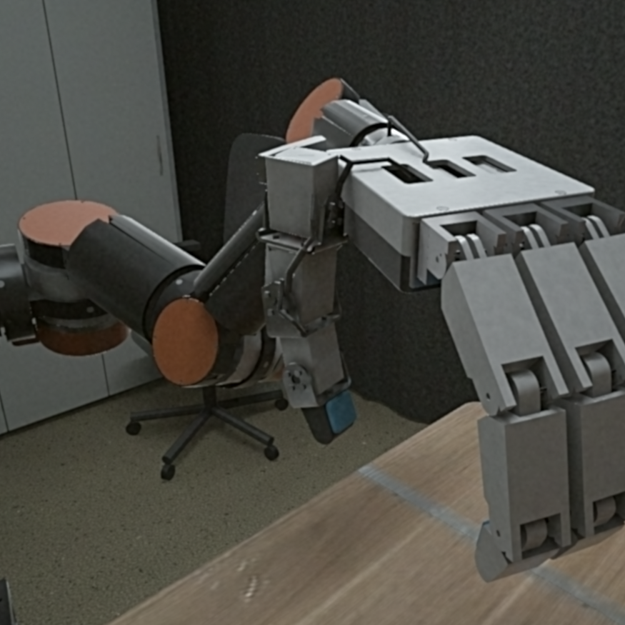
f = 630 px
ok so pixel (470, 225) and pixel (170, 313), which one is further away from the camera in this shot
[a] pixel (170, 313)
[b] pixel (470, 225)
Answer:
a
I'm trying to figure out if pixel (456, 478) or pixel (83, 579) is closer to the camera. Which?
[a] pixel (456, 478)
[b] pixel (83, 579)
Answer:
a
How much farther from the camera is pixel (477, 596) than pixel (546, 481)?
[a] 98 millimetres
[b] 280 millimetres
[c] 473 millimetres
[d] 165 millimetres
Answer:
b
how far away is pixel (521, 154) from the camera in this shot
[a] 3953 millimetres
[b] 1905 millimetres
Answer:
b
